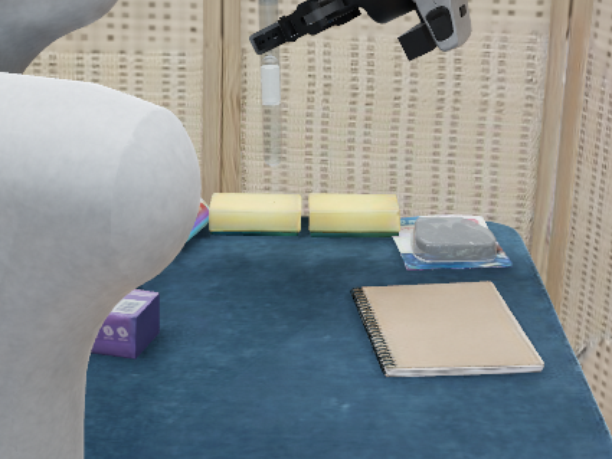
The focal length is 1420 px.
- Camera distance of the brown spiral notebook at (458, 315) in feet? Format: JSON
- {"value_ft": 4.8}
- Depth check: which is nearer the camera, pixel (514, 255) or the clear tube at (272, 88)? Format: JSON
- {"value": "clear tube at (272, 88)"}
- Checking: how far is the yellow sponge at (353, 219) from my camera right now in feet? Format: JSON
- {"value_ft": 5.5}
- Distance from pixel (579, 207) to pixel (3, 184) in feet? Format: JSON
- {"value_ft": 4.7}
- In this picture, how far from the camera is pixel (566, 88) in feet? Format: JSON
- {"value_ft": 6.6}
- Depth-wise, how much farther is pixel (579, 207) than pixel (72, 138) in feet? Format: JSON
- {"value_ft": 4.3}
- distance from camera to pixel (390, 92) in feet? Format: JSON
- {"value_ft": 6.7}
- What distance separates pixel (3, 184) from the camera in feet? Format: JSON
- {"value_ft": 2.3}
